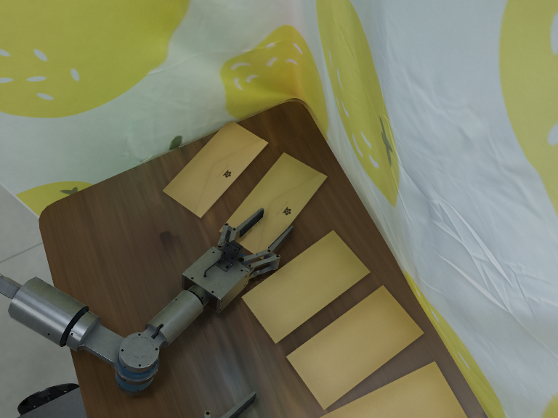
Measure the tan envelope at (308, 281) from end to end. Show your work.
Real size ~ 21.0 cm
Edges: (258, 320), (351, 250)
Apparent size = sqrt((351 - 258)**2 + (320 - 250)**2) = 116 px
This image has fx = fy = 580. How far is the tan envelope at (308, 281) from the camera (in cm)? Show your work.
Distance from the camera = focal length * real size / apparent size = 580 * 21.0 / 116 = 105.0 cm
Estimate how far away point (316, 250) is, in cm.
107.1
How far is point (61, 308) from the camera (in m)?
0.88
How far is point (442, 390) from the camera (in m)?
0.93
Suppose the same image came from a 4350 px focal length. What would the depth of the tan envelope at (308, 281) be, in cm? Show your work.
Distance from the camera = focal length * real size / apparent size = 4350 * 21.0 / 116 = 787.5 cm
